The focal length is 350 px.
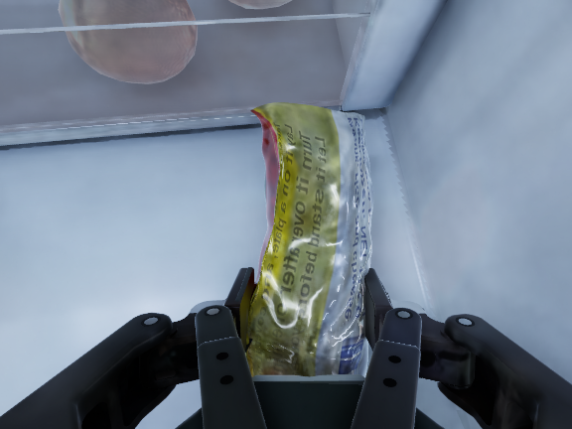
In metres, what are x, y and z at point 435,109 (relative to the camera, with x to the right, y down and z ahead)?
(0.073, -0.051, 0.167)

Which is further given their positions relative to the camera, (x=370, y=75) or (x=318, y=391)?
(x=370, y=75)

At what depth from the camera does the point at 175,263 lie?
0.207m

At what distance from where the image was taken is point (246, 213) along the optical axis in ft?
0.711

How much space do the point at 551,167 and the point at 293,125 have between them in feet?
0.324

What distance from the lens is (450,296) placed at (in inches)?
7.16

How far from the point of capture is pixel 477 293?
6.18 inches

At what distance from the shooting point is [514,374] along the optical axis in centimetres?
8.6

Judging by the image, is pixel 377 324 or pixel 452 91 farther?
pixel 452 91

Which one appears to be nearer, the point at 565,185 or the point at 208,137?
the point at 565,185

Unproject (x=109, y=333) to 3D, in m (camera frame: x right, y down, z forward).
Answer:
(-0.094, 0.064, 0.195)

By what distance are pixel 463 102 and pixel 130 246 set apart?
0.188m

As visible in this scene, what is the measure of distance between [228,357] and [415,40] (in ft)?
0.536

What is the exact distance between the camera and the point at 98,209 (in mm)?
215

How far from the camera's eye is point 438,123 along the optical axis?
16.6 cm

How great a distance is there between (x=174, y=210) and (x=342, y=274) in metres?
0.116

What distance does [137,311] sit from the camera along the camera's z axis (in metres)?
0.198
